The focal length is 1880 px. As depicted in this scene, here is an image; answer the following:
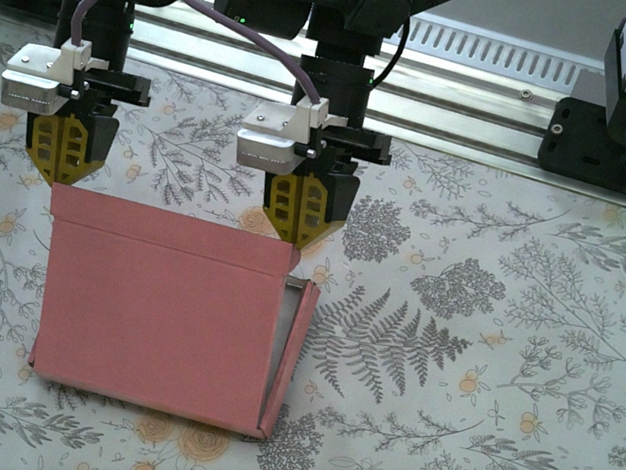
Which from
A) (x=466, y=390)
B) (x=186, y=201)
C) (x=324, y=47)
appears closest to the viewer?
(x=324, y=47)

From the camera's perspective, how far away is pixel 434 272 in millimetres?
1542

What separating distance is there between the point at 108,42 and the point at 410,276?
0.32 metres

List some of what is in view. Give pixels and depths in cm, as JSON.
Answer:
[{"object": "pink box", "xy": [206, 297], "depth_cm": 143.8}]

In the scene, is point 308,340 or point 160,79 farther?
point 160,79

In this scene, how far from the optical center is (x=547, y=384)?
148.4 cm

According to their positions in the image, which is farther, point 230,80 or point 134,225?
point 230,80

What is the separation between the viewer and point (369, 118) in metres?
1.62

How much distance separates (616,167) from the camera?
1.56m

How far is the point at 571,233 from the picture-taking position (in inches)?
60.98

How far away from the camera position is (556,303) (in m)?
1.52

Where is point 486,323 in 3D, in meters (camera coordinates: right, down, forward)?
(0.140, 0.071, 1.515)

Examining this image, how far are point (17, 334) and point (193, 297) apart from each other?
0.621 feet

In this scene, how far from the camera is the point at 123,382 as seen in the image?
147.7 cm

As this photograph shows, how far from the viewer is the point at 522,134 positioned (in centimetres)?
160.2

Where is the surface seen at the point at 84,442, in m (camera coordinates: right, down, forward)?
(-0.182, 0.165, 1.495)

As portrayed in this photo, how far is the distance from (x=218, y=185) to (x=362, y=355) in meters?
0.20

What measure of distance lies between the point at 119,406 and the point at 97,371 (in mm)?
43
